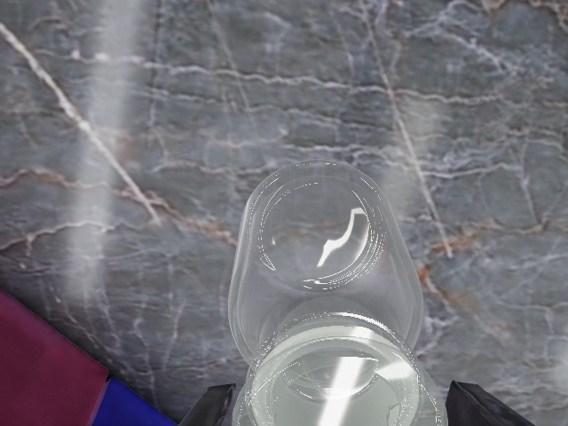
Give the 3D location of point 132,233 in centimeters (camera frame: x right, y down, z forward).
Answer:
(-4.6, 0.6, 20.0)

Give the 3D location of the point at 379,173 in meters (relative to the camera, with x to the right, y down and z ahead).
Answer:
(0.028, -0.012, 0.193)

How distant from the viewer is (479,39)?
0.585ft

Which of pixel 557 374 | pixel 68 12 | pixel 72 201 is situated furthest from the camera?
pixel 557 374

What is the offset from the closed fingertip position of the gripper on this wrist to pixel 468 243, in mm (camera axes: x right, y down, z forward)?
(47, -20, 85)

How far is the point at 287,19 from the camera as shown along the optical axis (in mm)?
177

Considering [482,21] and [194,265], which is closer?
[482,21]

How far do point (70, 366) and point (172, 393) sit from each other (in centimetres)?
3.6

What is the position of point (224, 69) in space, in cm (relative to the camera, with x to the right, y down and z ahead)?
(-1.6, -3.9, 18.2)

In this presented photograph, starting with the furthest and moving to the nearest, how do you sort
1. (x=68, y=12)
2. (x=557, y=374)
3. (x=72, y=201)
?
(x=557, y=374) > (x=72, y=201) > (x=68, y=12)

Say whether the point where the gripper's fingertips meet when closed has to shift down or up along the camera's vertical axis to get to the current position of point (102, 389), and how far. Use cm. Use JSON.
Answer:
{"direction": "down", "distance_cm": 2.8}

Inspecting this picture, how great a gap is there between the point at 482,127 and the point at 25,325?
0.149 m

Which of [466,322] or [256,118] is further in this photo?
[466,322]

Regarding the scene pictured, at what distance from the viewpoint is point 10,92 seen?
0.604ft

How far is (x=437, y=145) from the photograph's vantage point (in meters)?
0.189

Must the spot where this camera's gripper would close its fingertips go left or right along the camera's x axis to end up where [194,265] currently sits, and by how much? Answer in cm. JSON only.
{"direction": "left", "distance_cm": 3.7}

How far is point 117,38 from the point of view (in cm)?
17.8

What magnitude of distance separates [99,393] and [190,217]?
6.3 centimetres

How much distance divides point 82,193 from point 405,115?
3.80 inches

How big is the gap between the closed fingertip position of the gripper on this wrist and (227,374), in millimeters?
110

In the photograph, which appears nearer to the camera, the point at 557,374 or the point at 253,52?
the point at 253,52

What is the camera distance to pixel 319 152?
0.624 ft

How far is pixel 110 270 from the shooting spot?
0.672 feet

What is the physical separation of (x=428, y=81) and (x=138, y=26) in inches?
3.17

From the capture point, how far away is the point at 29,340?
0.200m

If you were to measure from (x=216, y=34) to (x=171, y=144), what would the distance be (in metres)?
0.034

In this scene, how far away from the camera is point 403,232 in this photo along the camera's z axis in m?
0.200
